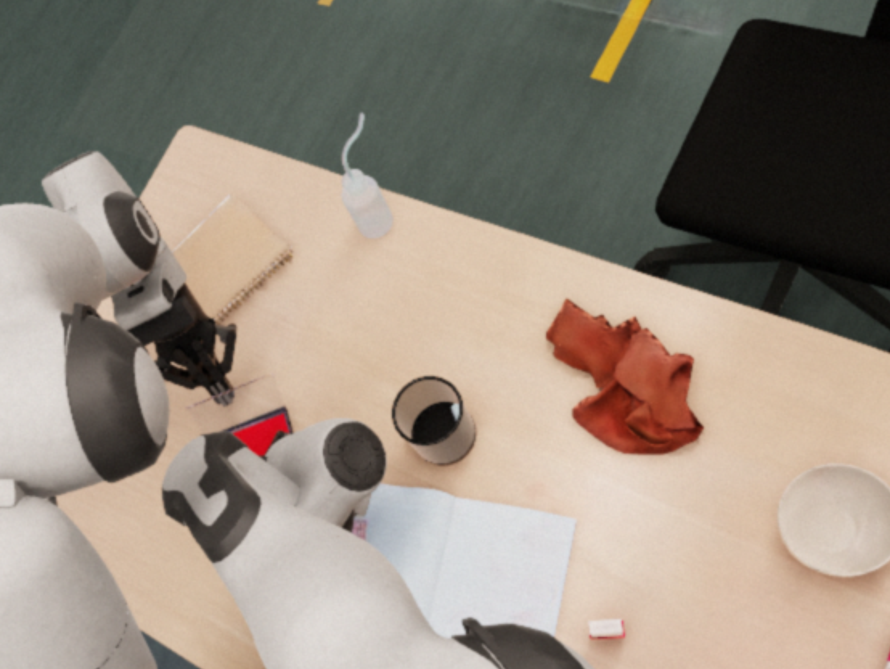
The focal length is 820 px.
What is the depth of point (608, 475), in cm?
98.5
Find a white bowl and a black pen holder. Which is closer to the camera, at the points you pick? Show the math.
White bowl: at (855, 518), depth ≈ 89.0 cm
Black pen holder: at (421, 399), depth ≈ 103.5 cm
Comparison: 89.0 < 103.5
Answer: white bowl
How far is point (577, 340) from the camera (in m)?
1.021
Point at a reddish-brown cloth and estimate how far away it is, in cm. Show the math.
Position in the image: (641, 409)
Opposite edges: (548, 329), (698, 436)
Span in the image = √((698 - 548)² + (436 - 329)²) = 184 px
Actual span ≈ 22.3 cm
Distance from the camera = focal length × actual span / span in the image = 820 × 22.3 / 184 = 99.4 cm
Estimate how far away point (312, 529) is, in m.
0.587
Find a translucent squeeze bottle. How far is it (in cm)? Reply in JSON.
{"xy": [378, 214], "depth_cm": 111.6}
